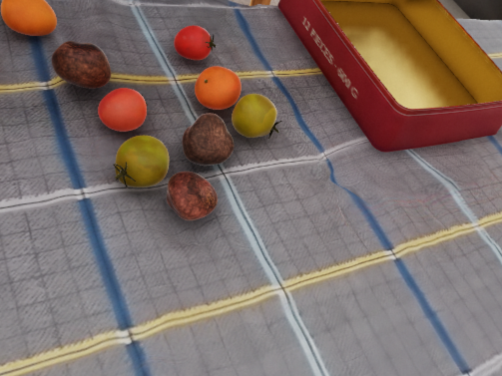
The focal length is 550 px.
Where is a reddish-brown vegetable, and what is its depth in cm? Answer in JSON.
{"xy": [200, 194], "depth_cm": 38.1}
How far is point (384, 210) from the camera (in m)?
0.476
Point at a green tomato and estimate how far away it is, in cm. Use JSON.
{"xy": [257, 108], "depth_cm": 45.1}
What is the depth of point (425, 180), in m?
0.524
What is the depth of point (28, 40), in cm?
45.3
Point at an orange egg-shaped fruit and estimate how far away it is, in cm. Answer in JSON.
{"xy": [18, 6], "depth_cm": 43.3}
